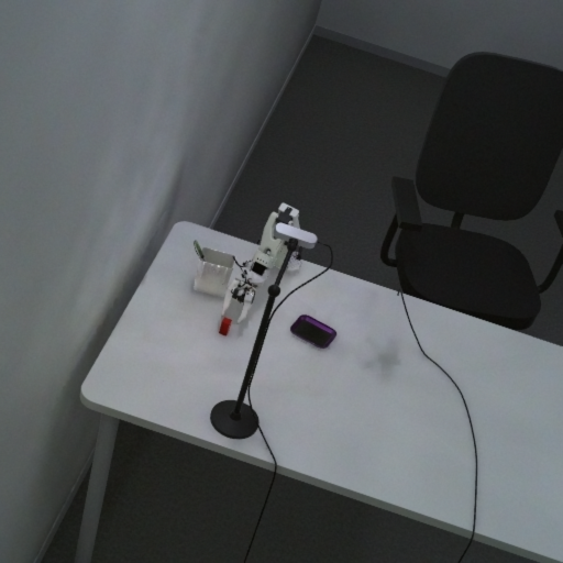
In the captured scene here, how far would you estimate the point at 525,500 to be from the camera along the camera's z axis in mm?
2229

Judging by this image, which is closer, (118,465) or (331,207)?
(118,465)

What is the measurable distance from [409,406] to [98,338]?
2.549ft

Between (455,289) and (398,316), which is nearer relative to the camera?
(398,316)

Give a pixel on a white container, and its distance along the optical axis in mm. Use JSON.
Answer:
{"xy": [214, 279], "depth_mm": 2489}

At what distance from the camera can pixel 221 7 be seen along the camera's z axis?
2.587 metres

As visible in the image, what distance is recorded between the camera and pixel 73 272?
1.955m

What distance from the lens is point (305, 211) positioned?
13.904 feet

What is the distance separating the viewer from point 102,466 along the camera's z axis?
2342 mm

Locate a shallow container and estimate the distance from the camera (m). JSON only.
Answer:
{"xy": [309, 327], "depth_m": 2.515}

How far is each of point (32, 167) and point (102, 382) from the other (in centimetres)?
81.3

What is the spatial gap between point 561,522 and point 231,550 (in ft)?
3.290

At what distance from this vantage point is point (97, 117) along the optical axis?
5.752ft

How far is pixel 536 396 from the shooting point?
8.271 ft

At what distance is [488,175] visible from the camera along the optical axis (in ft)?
11.037

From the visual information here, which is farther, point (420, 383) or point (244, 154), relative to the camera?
point (244, 154)

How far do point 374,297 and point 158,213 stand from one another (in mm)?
628

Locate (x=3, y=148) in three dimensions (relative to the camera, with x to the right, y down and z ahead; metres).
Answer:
(-0.377, -0.180, 1.343)

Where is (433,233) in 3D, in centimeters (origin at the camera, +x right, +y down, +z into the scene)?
(53.1, -16.7, 344.7)
